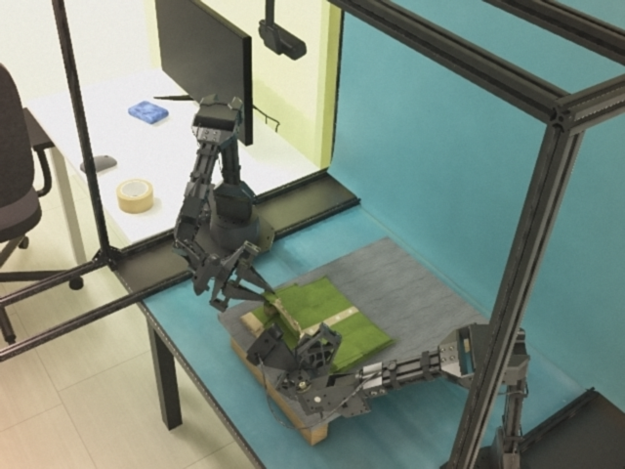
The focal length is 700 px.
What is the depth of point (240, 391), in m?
1.543
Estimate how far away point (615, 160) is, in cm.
134.3
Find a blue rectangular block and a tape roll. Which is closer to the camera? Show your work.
Blue rectangular block: pixel (149, 114), depth ≈ 237.0 cm
Tape roll: pixel (125, 205), depth ≈ 199.3 cm
Compare the depths: 199.3 < 237.0
Answer: tape roll
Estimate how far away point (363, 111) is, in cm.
194.7
